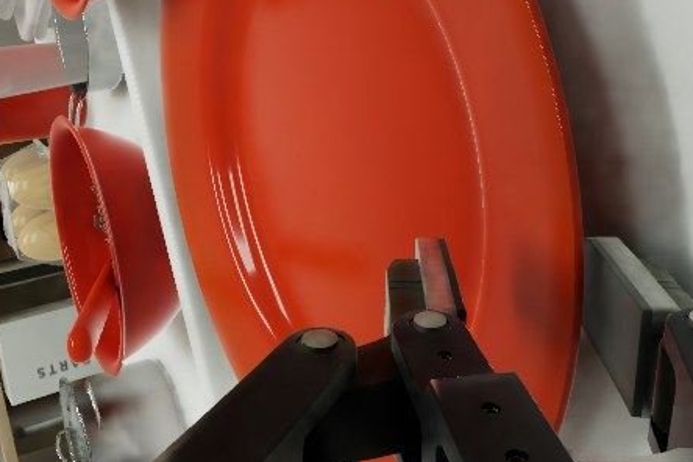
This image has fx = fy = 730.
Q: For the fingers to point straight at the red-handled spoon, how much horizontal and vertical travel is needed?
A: 16.3 cm left, 9.8 cm down
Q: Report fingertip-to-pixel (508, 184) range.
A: about 2.1 cm
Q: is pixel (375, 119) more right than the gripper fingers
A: no
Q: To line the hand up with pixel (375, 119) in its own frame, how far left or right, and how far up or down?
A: 3.0 cm left, 1.9 cm up
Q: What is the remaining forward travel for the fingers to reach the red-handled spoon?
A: about 15.4 cm
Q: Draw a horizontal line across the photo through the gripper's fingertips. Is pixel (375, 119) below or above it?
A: above
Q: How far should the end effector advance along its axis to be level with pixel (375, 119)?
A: about 7.7 cm
